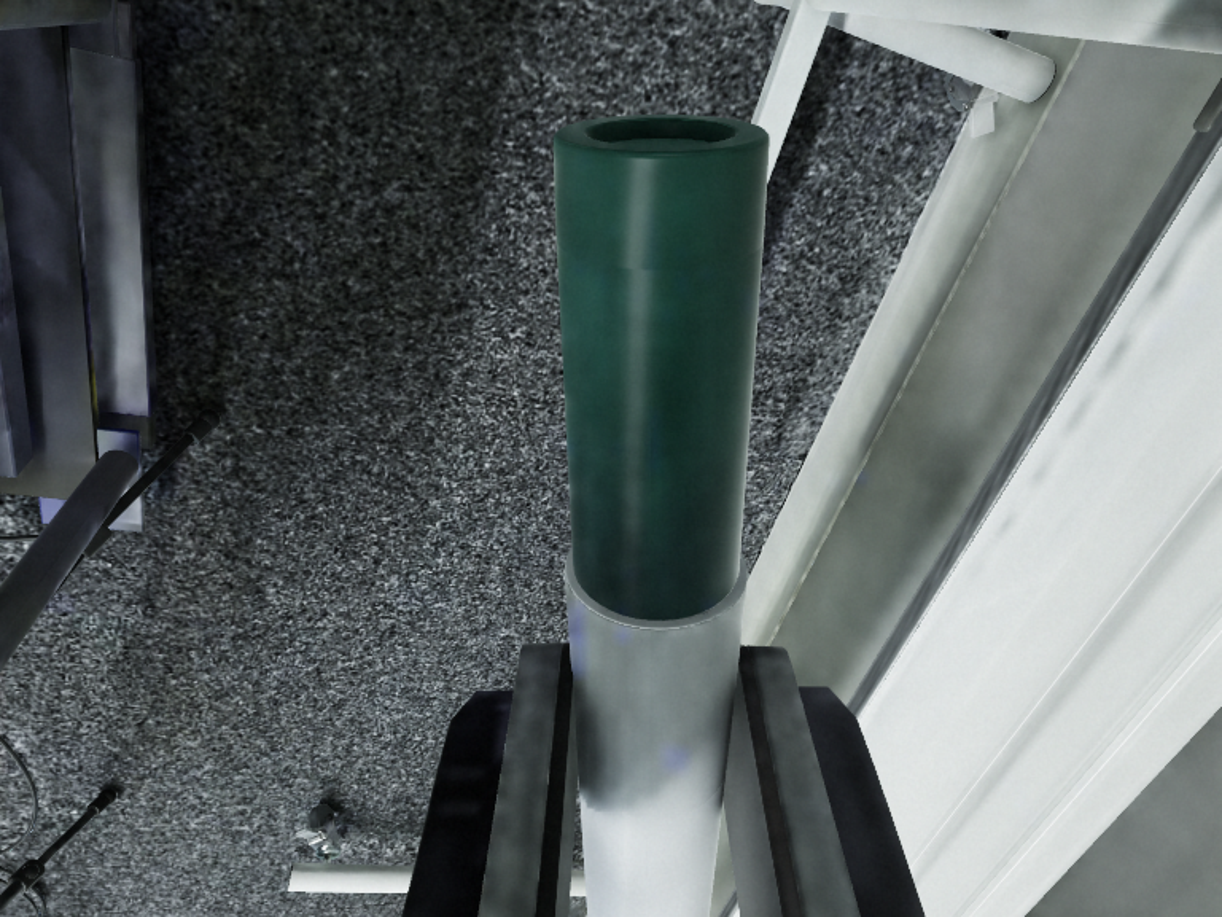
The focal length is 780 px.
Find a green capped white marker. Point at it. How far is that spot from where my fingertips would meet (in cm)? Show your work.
Where the fingertips would meet: pixel (649, 700), depth ≈ 9.8 cm
Green capped white marker: pixel (657, 737), depth ≈ 8.2 cm
Forward = object depth - fingertip depth = 8.2 - 9.8 = -1.6 cm
Right of the fingertips ≈ 0.0 cm
Down from the fingertips ≈ -0.1 cm
Total distance = √(forward² + right² + down²) = √((-1.6)² + 0.0² + (-0.1)²) = 1.6 cm
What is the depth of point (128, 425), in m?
0.833
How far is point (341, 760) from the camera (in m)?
1.182
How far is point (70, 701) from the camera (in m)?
1.045
